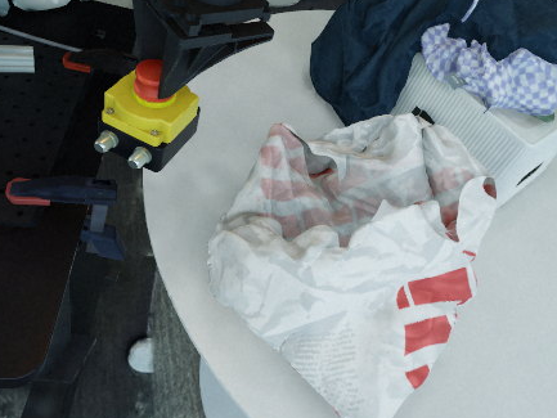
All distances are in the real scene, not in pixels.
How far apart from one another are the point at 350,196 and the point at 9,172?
0.39 m

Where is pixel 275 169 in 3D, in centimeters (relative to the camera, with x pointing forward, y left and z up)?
(54.9, 0.1, 4.9)

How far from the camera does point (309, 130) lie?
730 millimetres

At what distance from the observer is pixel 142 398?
1.26 m

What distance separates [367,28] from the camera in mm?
675

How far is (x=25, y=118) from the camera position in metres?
0.59

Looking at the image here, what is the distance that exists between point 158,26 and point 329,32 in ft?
1.24

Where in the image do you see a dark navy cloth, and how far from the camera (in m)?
(376,28), 0.669 m

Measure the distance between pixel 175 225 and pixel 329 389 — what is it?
0.25 m

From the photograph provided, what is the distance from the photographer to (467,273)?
1.549 ft

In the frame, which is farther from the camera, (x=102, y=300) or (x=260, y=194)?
(x=102, y=300)

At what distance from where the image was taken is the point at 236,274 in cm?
45.6

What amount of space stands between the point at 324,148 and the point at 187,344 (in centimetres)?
93.7

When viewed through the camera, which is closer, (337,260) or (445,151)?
(337,260)

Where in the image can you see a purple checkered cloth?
[459,63]

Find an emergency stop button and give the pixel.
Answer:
(171,122)

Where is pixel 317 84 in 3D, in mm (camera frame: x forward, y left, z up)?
(774, -67, 214)

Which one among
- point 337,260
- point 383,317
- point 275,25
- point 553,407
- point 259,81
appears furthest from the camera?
point 275,25

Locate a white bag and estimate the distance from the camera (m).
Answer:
(342, 206), 0.596 m

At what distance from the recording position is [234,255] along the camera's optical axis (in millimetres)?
461

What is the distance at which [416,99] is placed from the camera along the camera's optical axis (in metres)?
0.69
